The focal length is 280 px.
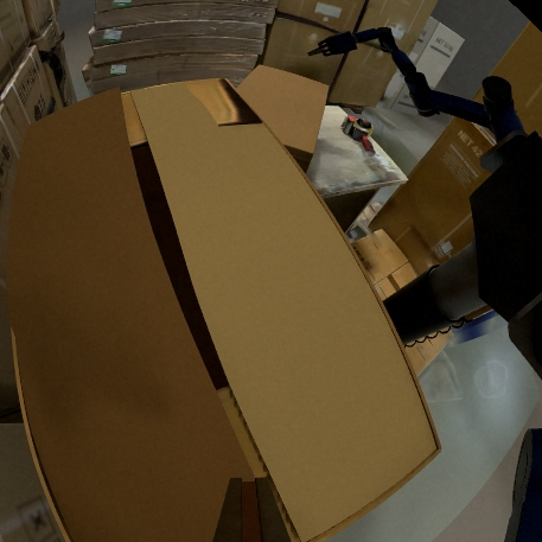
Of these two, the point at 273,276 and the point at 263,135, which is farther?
the point at 263,135

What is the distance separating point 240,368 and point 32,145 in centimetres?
36.5

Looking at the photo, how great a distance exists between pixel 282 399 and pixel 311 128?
0.767m

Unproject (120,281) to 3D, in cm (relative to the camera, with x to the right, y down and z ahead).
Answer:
(-10.9, 0.5, 18.4)

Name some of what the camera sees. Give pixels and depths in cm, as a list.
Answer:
- open carton (177, 307): 18.2 cm

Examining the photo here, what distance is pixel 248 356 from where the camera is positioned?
185mm

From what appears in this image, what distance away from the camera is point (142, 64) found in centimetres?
116.7

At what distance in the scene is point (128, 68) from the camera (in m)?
1.146

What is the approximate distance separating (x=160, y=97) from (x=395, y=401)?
0.436 meters

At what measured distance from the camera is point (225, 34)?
1160mm

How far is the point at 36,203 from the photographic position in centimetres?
20.4

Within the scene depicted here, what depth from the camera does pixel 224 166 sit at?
0.266m

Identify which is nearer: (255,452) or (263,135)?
(255,452)

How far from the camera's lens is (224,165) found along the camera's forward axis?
0.877 feet

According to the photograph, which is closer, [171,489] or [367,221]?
[171,489]

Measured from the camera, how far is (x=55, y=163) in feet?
0.748

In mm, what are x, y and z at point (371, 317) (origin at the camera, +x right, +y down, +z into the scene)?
(87, 38, 228)

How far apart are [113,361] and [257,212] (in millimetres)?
169
